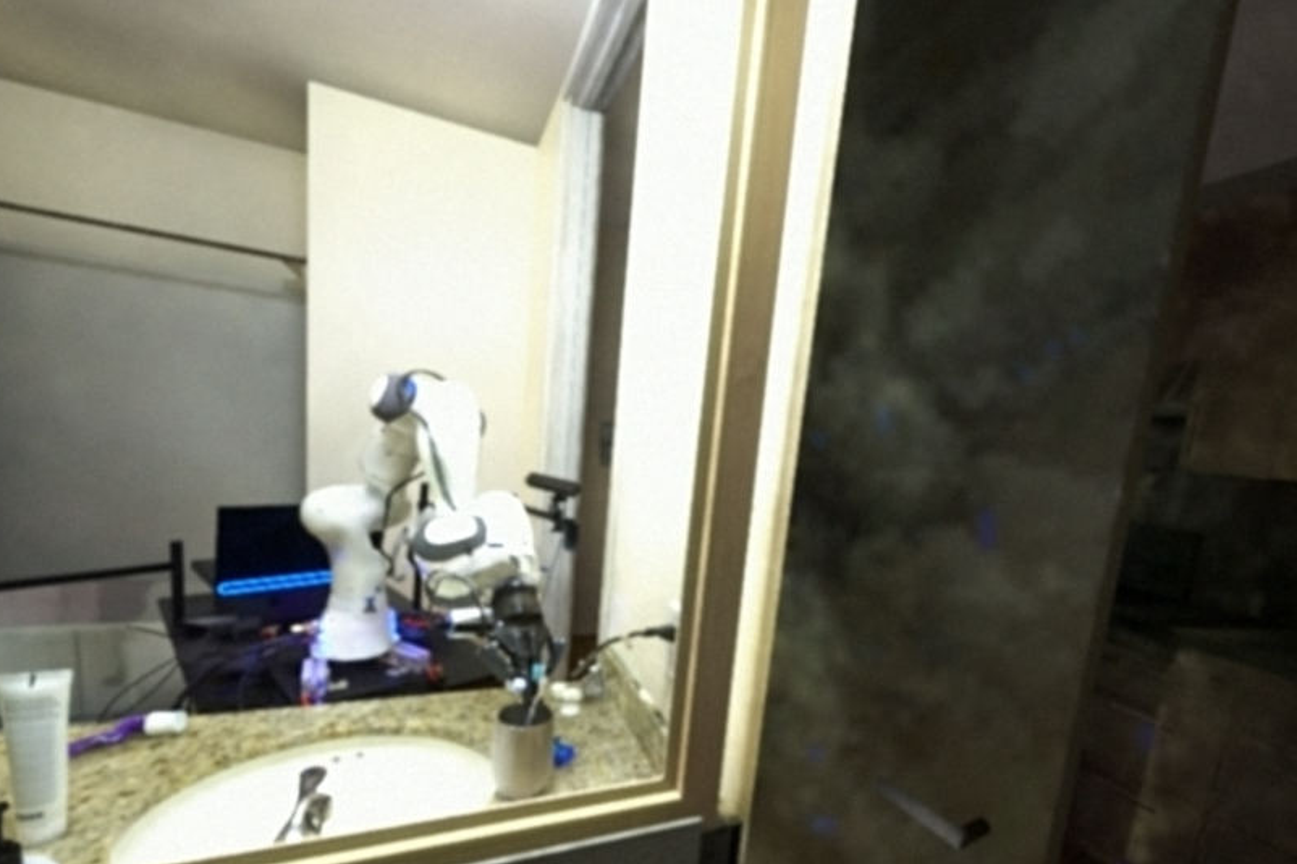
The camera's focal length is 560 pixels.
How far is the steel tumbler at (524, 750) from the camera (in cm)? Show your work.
Physical size ~ 8.5 cm
Opposite edges: (491, 747), (554, 753)
Apparent size = sqrt((554 - 491)**2 + (753 - 747)**2) = 63 px
Distance from the camera = focal length * physical size / apparent size = 560 * 8.5 / 63 = 75.6 cm
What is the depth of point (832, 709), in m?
0.84
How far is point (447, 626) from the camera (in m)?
0.85
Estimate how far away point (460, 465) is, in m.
0.99
